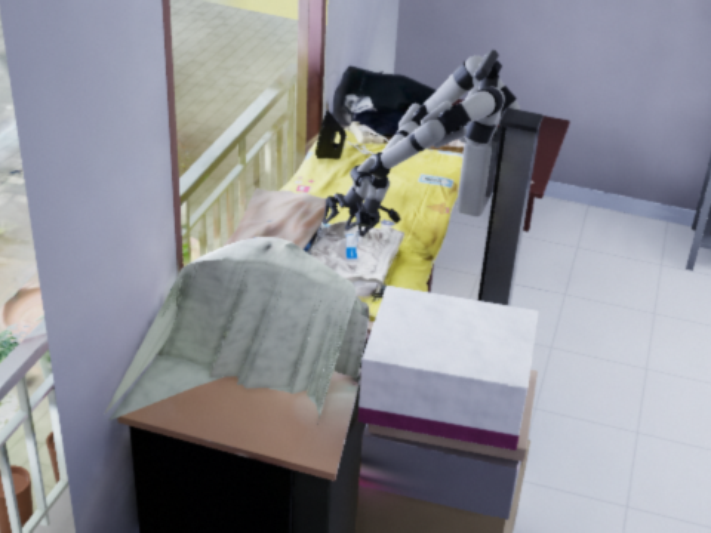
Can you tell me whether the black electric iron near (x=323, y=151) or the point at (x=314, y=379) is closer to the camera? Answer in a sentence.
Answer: I'd say the point at (x=314, y=379).
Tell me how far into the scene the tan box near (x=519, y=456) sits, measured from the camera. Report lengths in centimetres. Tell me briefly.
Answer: Estimated at 314 centimeters.
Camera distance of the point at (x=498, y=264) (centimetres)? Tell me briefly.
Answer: Roughly 392 centimeters from the viewpoint.
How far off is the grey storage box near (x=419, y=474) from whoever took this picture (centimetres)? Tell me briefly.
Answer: Maybe 325 centimeters.
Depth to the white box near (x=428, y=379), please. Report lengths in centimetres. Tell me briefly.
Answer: 304 centimeters, roughly.
